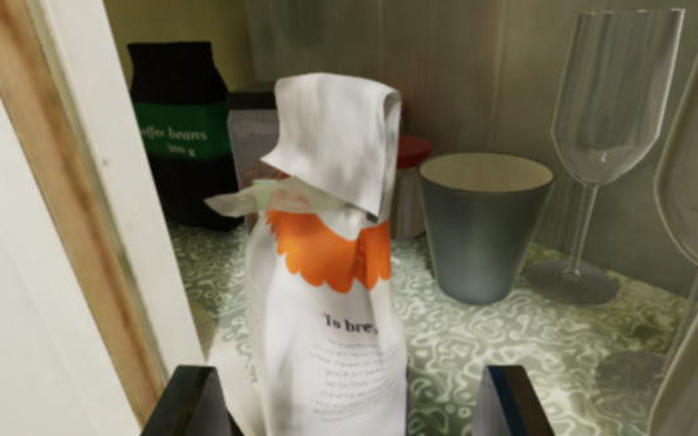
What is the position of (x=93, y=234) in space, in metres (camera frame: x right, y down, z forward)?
(-0.128, 0.009, 0.214)

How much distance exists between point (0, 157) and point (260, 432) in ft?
0.597

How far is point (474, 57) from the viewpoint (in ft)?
1.308

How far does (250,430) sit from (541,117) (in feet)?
1.090

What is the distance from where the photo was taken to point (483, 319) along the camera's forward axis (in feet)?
0.991

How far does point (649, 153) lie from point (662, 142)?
11 mm

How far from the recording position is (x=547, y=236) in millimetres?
389

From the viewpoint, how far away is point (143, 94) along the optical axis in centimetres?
43.8

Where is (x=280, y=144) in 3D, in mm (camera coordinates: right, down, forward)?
(-33, -35, 206)

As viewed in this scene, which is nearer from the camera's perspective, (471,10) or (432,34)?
(471,10)

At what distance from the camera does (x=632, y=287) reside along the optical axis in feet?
1.072

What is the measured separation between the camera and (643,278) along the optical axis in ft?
1.087

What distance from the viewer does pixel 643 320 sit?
0.950ft

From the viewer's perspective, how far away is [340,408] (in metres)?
0.173

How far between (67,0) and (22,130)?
0.058 metres

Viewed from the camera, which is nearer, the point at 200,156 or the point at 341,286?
the point at 341,286

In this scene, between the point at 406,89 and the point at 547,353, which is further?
the point at 406,89
